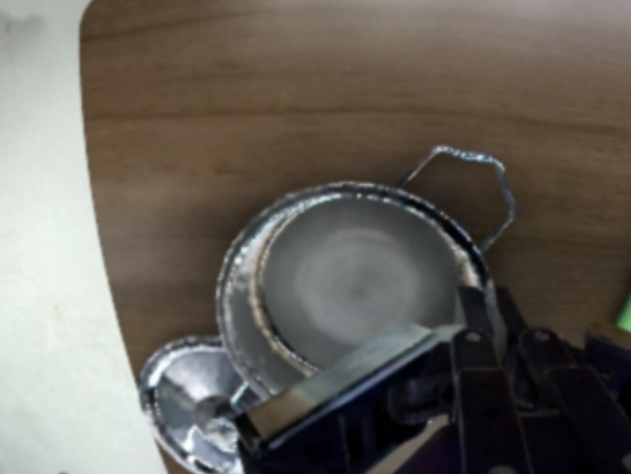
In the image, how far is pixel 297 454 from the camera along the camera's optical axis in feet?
0.265

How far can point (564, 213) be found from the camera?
158 millimetres

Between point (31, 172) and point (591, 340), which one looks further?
point (31, 172)

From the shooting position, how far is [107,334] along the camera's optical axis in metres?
1.107

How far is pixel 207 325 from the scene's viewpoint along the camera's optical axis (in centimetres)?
20.0

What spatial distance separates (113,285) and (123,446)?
1.304 metres

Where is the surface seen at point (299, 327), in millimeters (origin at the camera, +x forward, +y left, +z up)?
(191, 7, -38)

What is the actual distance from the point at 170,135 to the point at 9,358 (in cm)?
145.7

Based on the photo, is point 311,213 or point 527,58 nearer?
point 527,58

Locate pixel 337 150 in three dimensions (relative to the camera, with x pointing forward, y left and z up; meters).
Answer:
(0.167, -0.008, 0.032)

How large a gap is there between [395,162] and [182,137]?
83 millimetres

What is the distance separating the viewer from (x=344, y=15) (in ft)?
0.500

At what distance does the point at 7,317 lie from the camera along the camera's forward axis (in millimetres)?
1169

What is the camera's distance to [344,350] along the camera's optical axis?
0.625 feet

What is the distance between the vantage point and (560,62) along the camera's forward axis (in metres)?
0.142

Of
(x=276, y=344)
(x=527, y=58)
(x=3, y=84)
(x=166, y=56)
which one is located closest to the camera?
(x=527, y=58)

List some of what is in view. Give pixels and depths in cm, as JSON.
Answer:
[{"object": "silver pot", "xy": [346, 266], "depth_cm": 17.9}]

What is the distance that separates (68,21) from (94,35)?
94.6 centimetres
